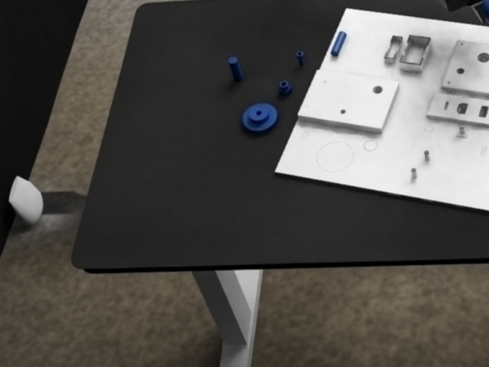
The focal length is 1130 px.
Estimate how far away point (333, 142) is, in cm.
187.9
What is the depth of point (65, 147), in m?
3.001
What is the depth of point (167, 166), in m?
1.904
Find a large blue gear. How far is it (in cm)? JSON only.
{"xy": [255, 124], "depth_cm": 192.4}
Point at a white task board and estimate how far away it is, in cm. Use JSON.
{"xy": [429, 127], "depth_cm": 187.0}
